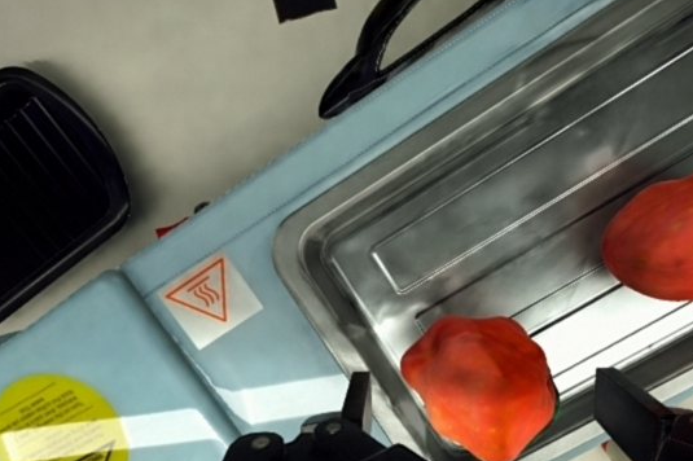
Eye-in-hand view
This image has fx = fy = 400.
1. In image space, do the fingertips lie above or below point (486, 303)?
Below.
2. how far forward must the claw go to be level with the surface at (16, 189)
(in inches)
8.3 inches.
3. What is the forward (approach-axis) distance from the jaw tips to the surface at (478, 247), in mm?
15 millimeters.
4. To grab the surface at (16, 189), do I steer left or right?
Left.
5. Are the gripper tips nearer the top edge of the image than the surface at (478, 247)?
No.
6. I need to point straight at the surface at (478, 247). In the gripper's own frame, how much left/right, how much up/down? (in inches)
0.1 inches to the right, 2.1 inches up.
